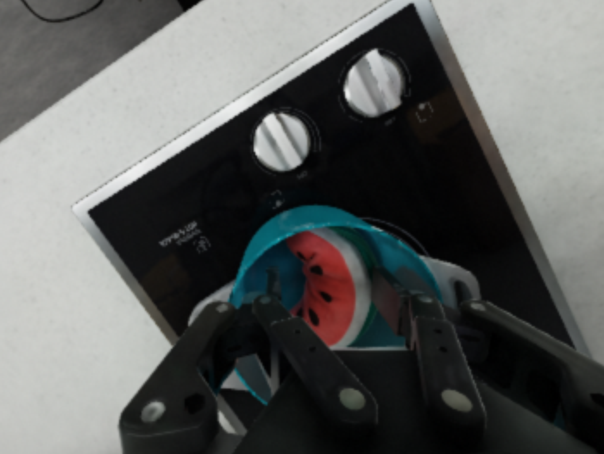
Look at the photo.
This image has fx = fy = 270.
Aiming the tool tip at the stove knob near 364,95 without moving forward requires one inch to the right and five inches up.
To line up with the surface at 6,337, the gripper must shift left.
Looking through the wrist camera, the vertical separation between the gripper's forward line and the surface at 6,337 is three inches down.
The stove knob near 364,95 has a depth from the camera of eight inches.
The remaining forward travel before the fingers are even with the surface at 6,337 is two inches.
